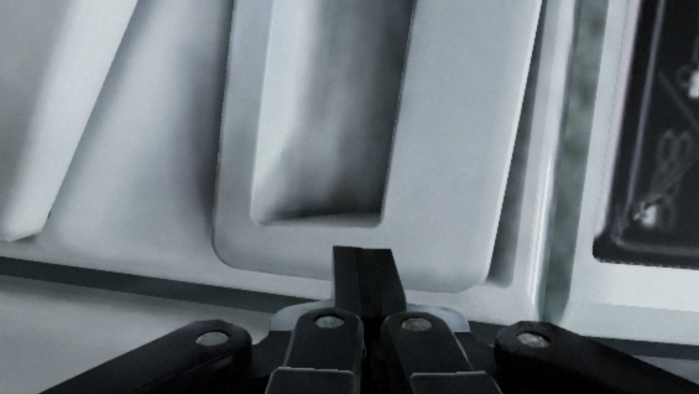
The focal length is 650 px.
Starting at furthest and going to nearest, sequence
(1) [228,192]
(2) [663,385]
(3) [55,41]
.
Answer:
(1) [228,192]
(3) [55,41]
(2) [663,385]

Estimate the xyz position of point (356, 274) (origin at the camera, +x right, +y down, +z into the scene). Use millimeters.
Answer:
(2, 16, 137)

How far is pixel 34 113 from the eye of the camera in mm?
201

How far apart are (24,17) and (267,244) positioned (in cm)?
10.3

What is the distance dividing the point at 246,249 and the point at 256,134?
0.132 ft

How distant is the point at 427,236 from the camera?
8.39 inches

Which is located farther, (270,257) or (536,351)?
(270,257)

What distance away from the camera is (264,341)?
0.115 metres

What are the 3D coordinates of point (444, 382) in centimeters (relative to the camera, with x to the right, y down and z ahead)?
(1.3, 2.5, 8.7)

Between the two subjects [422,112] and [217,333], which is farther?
[422,112]

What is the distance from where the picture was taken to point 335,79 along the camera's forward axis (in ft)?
0.757

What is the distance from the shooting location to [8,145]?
20.4 cm

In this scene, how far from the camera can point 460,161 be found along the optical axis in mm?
207

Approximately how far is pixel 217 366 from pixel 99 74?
15.1cm

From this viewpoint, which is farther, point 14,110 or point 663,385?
point 14,110

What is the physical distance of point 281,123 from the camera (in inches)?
8.76

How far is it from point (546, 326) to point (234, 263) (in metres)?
0.137

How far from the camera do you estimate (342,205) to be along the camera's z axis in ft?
0.792

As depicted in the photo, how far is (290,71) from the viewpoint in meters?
0.220

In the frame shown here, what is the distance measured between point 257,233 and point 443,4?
96 millimetres

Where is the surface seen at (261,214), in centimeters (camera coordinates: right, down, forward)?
(-3.1, 0.6, 22.5)

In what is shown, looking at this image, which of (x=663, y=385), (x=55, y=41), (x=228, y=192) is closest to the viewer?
(x=663, y=385)

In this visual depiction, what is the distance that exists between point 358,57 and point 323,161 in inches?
1.53
